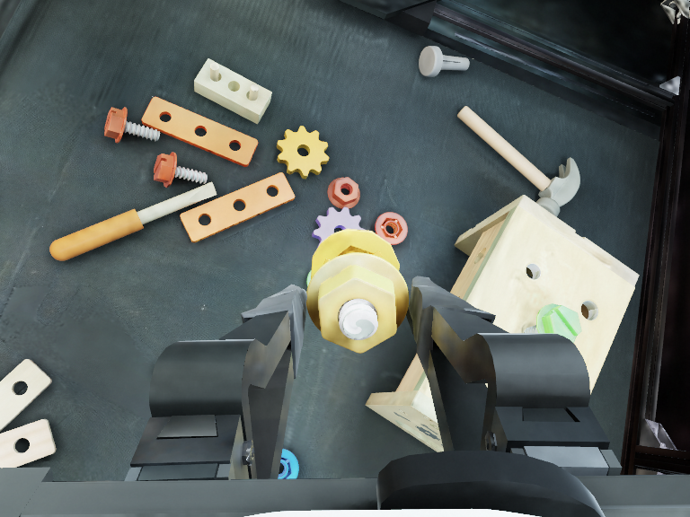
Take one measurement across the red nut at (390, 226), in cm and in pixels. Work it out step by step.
Physical span ≈ 3.4 cm
Edge pixels: (380, 216), (403, 239)
Span in the image = √((403 - 380)² + (239 - 216)²) = 33 px
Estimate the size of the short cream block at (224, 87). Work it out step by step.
Physical span ≈ 7.3 cm
Edge pixels: (198, 73), (265, 109)
Span in the image = √((265 - 198)² + (109 - 73)²) = 76 px
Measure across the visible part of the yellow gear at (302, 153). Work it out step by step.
Physical span ≈ 5.6 cm
Edge pixels: (302, 125), (302, 178)
Span in the image = 178 - 125 = 53 px
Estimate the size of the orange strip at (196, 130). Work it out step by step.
Physical span ≈ 11.0 cm
Edge pixels: (146, 109), (253, 154)
Span in the image = √((253 - 146)² + (154 - 109)²) = 116 px
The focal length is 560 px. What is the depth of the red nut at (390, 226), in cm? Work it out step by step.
Depth = focal length × physical span / span in the image = 560 × 3.4 / 33 = 57.7 cm
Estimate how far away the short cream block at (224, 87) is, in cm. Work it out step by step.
Depth = focal length × physical span / span in the image = 560 × 7.3 / 76 = 53.8 cm
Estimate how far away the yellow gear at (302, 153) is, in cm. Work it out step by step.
Depth = focal length × physical span / span in the image = 560 × 5.6 / 53 = 59.2 cm
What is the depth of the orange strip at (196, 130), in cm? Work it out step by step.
Depth = focal length × physical span / span in the image = 560 × 11.0 / 116 = 53.1 cm
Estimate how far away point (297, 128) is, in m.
0.58
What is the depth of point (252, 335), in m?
0.14
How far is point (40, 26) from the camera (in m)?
0.54
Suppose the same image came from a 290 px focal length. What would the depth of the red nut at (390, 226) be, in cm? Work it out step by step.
Depth = focal length × physical span / span in the image = 290 × 3.4 / 33 = 29.9 cm
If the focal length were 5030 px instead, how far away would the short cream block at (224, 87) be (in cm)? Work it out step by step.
Depth = focal length × physical span / span in the image = 5030 × 7.3 / 76 = 483.1 cm
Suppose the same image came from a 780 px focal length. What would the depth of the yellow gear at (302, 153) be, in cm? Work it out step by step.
Depth = focal length × physical span / span in the image = 780 × 5.6 / 53 = 82.4 cm
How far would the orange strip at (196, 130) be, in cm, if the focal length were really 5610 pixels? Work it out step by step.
Depth = focal length × physical span / span in the image = 5610 × 11.0 / 116 = 532.0 cm
